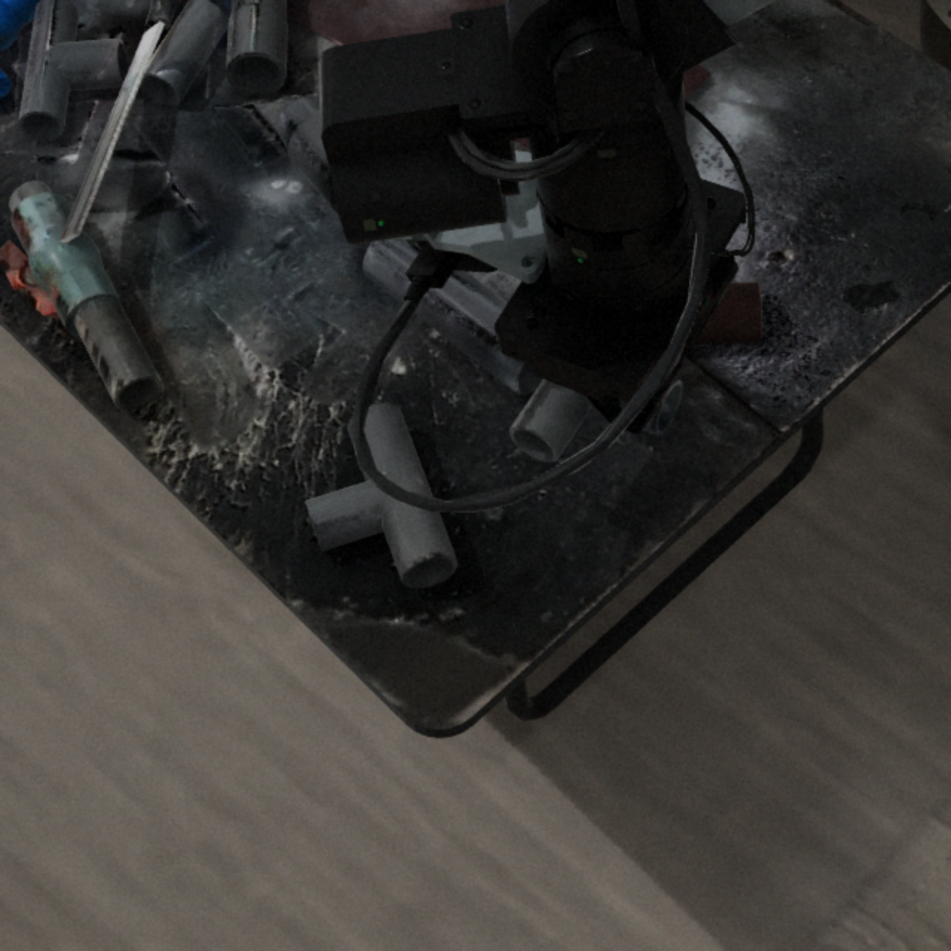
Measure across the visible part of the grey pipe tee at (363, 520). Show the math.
True size: about 7.4 cm
Opposite edges: (312, 499), (457, 560)
Size in pixels = sqrt((457 - 312)^2 + (560 - 499)^2) = 157 px
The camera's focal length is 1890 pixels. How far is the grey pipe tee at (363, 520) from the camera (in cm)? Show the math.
Distance = focal length * true size / size in pixels = 1890 * 7.4 / 157 = 89.1 cm
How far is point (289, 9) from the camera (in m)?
1.058
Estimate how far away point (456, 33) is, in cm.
65.6
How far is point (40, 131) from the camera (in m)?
1.023
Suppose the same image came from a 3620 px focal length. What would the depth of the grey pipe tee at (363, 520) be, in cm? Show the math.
Distance = focal length * true size / size in pixels = 3620 * 7.4 / 157 = 170.6 cm
